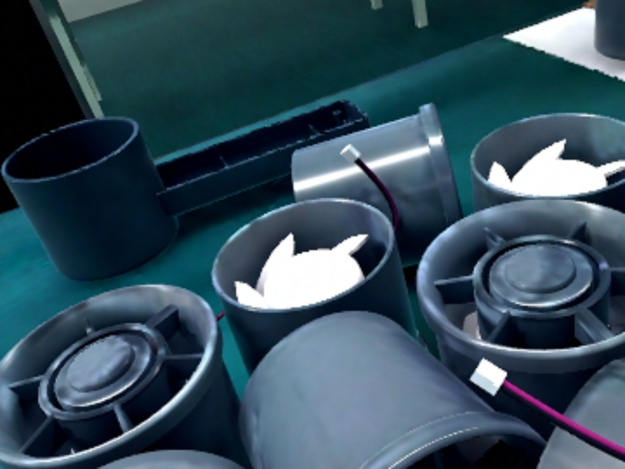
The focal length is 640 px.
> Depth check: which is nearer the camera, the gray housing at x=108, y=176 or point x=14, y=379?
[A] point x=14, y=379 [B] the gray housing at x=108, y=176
A
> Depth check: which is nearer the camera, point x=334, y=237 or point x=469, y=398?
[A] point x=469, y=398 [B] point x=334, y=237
A
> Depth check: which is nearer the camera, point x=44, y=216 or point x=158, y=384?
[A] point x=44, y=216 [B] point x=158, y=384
B
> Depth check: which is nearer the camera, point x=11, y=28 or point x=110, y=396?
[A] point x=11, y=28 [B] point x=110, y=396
B
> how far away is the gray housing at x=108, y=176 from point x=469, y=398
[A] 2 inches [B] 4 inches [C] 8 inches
C
